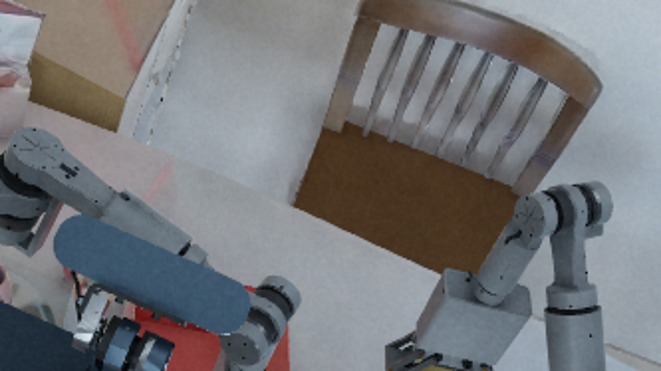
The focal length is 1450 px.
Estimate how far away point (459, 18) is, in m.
2.58
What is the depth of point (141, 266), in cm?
107.0
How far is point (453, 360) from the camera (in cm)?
162.7
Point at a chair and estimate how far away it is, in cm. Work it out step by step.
Location: (447, 219)
Endpoints: (335, 80), (543, 176)
Size in the image = √((543 − 335)² + (176 − 80)²) = 229 px
Actual size ≈ 42.3 cm
Distance = focal length × actual size ÷ size in the image = 1450 × 42.3 ÷ 229 = 267.8 cm
